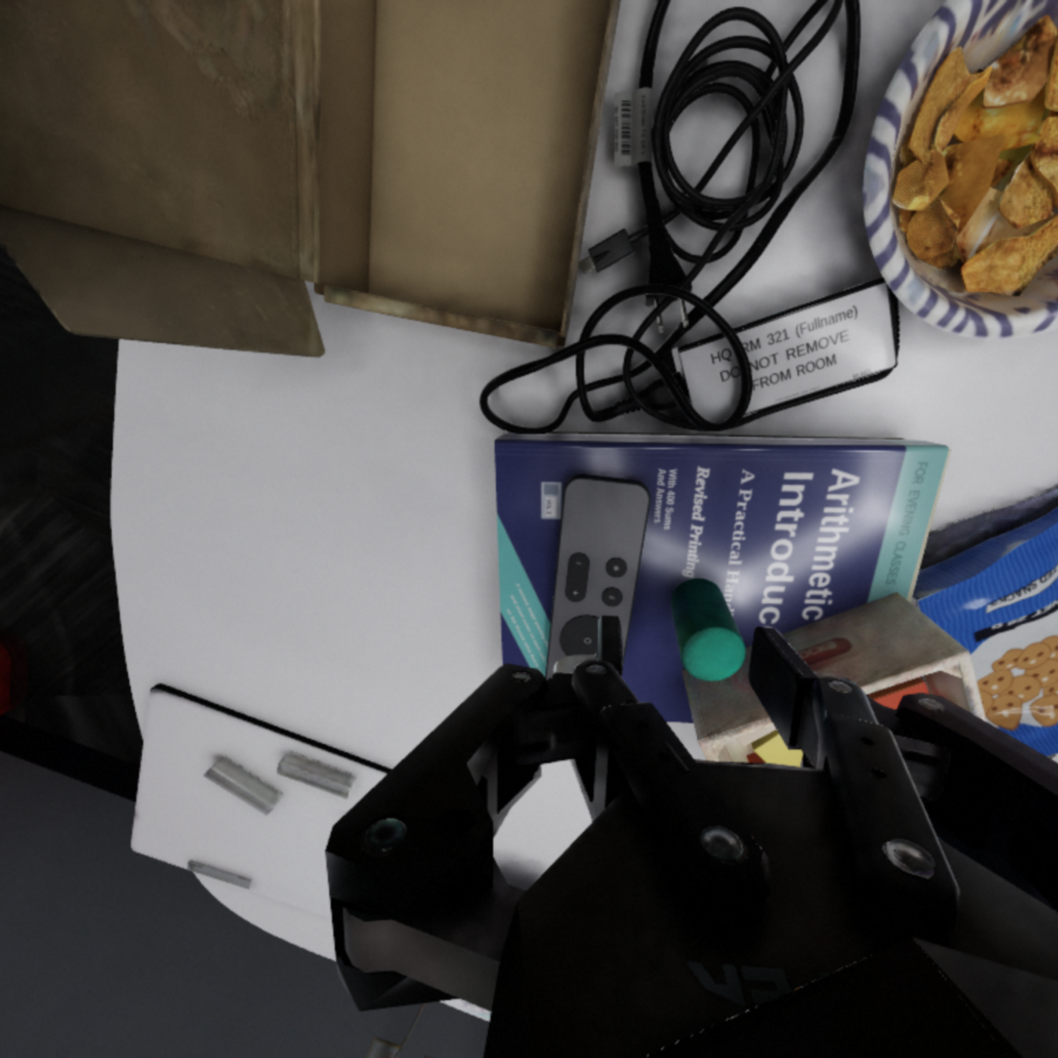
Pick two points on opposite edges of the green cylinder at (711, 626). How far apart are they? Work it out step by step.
Real size ≈ 2.9 cm
Edges: (677, 641), (732, 618)
Size in pixels = √((732 − 677)² + (641 − 618)²) = 60 px
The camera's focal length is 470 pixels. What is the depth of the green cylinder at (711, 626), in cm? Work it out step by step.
Depth = focal length × real size ÷ size in pixels = 470 × 2.9 ÷ 60 = 22.7 cm
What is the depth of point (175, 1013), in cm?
107.2
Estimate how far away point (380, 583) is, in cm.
33.4
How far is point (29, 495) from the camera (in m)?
1.16
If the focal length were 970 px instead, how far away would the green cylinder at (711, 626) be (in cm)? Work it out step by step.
Depth = focal length × real size ÷ size in pixels = 970 × 2.9 ÷ 60 = 46.9 cm
